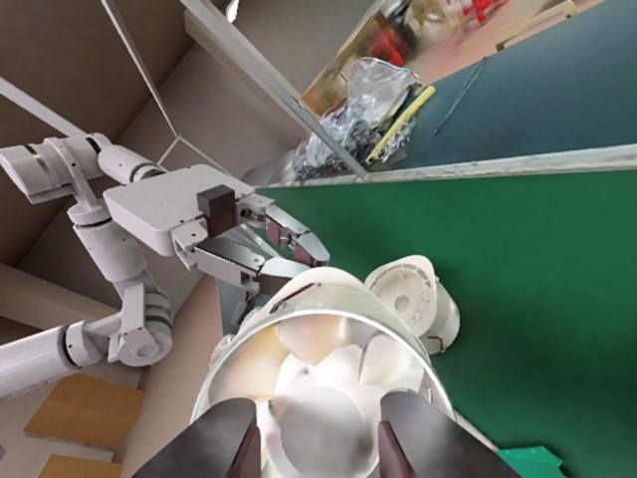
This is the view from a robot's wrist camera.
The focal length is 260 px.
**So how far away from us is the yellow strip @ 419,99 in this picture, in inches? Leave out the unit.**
36.0

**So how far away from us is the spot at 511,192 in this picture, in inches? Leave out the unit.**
18.3

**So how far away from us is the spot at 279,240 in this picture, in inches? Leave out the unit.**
13.3

